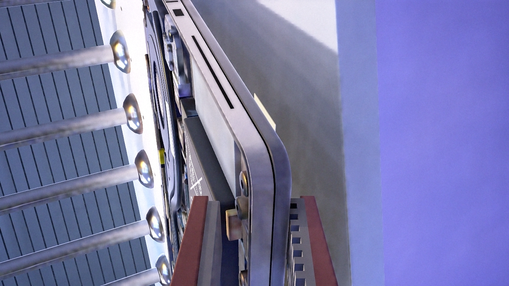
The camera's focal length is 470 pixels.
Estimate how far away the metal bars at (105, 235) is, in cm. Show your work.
Real span ≈ 17.0 cm
Opposite edges: (22, 255), (161, 223)
Span in pixels = √((161 − 22)² + (255 − 223)²) = 143 px
Depth = focal length × real span / span in pixels = 470 × 17.0 / 143 = 55.9 cm
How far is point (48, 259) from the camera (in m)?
0.574
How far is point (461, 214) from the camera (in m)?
1.045
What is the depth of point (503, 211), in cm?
110.7
